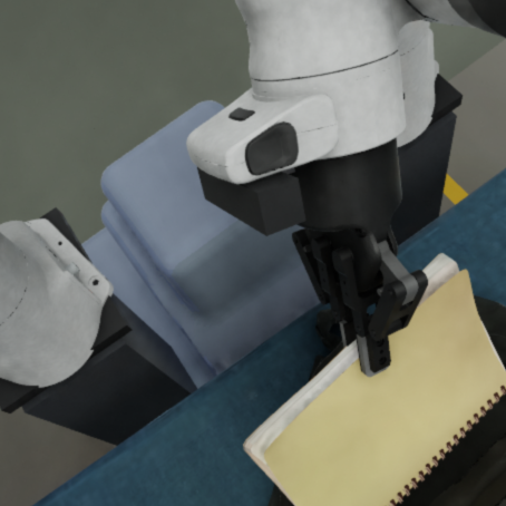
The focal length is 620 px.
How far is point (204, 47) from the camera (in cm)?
195.0
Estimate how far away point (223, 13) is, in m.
1.99
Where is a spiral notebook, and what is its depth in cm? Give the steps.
Pixel: (372, 440)
Endpoints: (292, 503), (481, 322)
Apparent size = √((481 - 292)² + (503 - 322)²) = 262 px
Actual size ≈ 21.0 cm
Depth = focal length · actual size / apparent size = 620 · 21.0 / 262 = 49.7 cm
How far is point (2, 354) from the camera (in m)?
0.64
